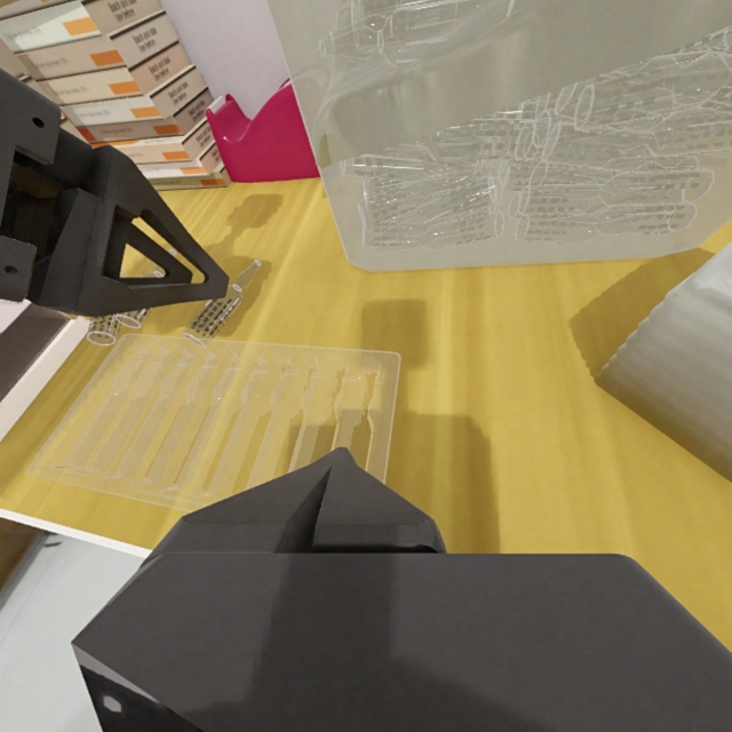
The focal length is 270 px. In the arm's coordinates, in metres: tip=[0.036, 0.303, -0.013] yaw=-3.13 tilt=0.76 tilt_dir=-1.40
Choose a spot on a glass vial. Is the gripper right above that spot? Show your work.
Glass vial: at (203, 321)
Where the gripper would land: (352, 468)
Gap right in the picture ≈ -0.106 m
Gap up in the picture ≈ 0.096 m
Picture right, in the arm's axes = (cos(yaw), sin(yaw)) = (cos(-3.13), sin(-3.13)) = (-1.000, -0.012)
Picture up, in the arm's axes = (-sin(yaw), cos(yaw)) = (0.012, -1.000)
Move = gap right · picture right + gap up · picture up = -0.106 · (-1.000, -0.012) + 0.096 · (0.012, -1.000) = (0.107, -0.095) m
New position = tip + move = (0.036, 0.303) + (0.107, -0.095) = (0.143, 0.208) m
Distance to move = √(0.107² + (-0.095)²) = 0.143 m
Lined up (within 0.02 m)? 0.143 ≥ 0.02, so no
